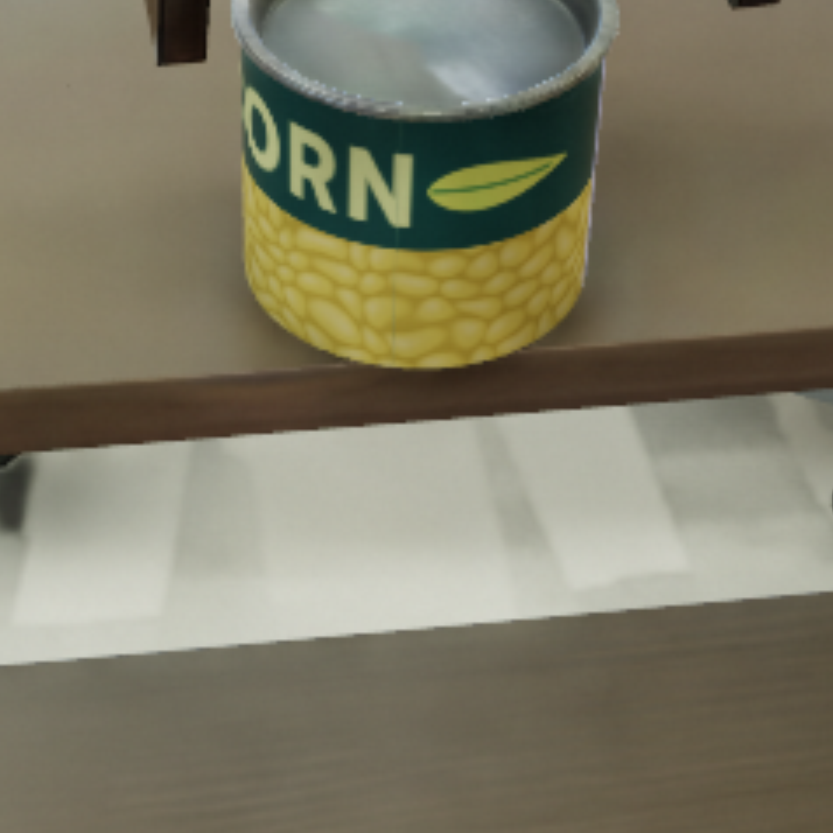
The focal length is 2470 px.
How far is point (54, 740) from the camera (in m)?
0.54
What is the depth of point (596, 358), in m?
0.44
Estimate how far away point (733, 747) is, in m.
0.54
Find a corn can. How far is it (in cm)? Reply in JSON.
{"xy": [467, 138], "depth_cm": 40.4}
